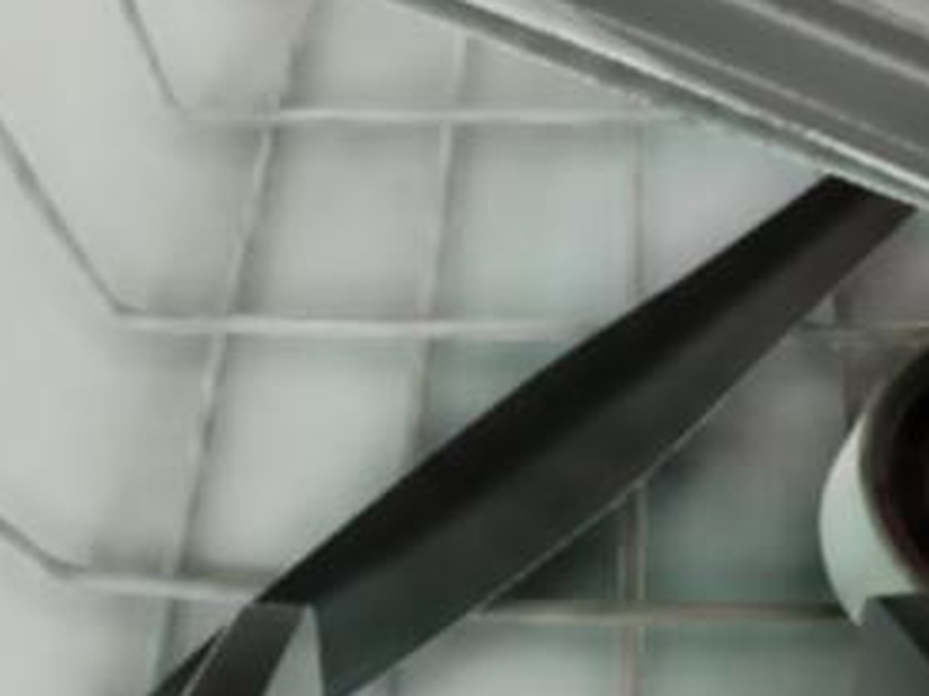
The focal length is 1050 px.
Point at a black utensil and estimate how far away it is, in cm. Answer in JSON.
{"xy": [467, 507], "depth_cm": 14.1}
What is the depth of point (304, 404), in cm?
16.8
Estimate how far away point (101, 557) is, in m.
0.15
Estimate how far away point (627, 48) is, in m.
0.02
